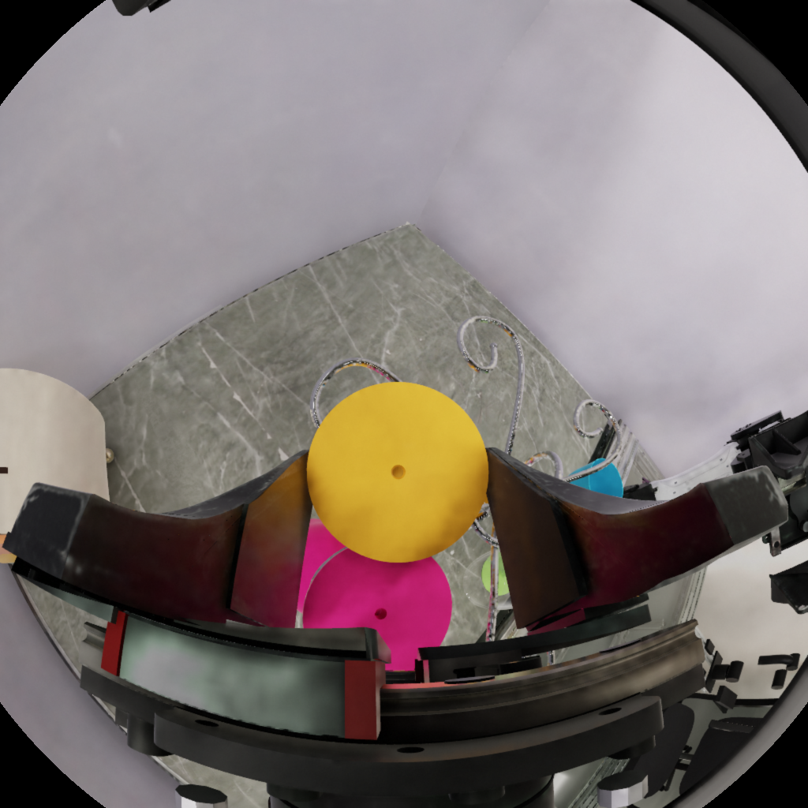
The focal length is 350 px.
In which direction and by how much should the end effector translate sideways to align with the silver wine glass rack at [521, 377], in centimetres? right by 9.0 cm
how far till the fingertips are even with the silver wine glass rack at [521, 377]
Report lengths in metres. ~0.089 m
